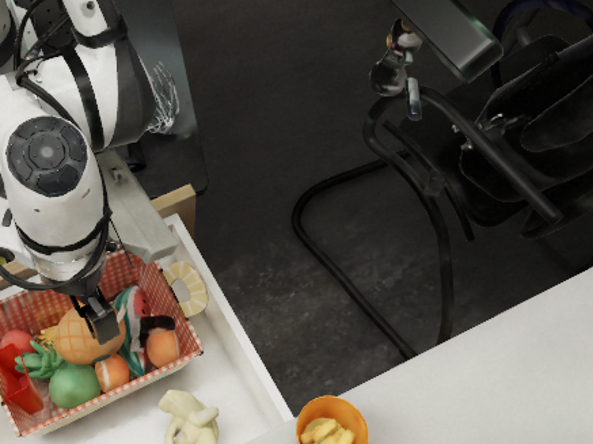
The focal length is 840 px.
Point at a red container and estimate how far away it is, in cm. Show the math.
Location: (27, 389)
Edge pixels: (1, 348), (33, 413)
Size in pixels = √((33 − 1)² + (413 − 348)²) = 72 px
Real size ≈ 9.6 cm
Depth = focal length × real size ÷ size in pixels = 840 × 9.6 ÷ 72 = 112.0 cm
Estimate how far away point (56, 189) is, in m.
0.70
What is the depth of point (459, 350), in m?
1.02
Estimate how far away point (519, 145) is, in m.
1.42
